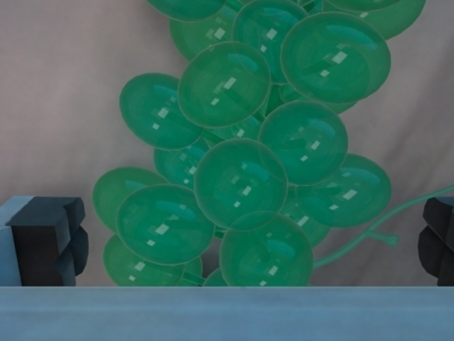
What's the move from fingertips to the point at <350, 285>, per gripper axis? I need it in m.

0.037 meters to the right; 0.040 meters down; 0.033 meters forward.

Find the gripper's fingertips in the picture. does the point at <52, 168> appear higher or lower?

Higher.

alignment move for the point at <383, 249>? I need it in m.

0.046 meters to the right; 0.026 meters down.

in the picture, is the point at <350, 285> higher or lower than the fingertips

Lower.

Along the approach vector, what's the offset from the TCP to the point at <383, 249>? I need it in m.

Roughly 0.033 meters.

